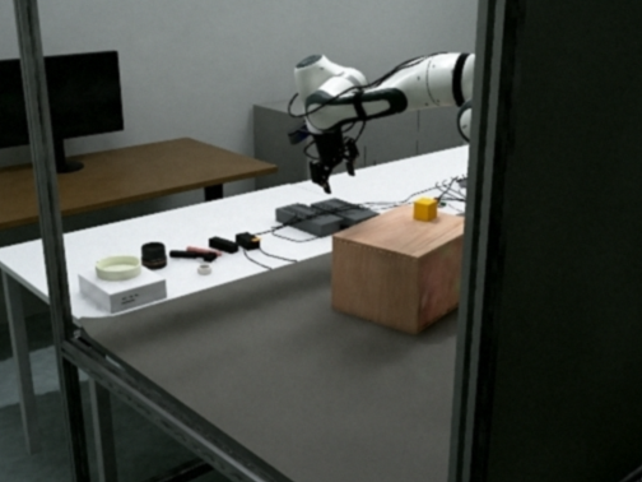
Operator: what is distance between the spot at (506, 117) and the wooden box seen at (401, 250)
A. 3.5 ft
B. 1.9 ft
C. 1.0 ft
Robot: A
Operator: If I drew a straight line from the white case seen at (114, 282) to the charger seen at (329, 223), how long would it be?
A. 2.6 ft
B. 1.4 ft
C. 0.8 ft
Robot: A
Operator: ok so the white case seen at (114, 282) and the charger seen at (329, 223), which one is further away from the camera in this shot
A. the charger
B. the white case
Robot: A
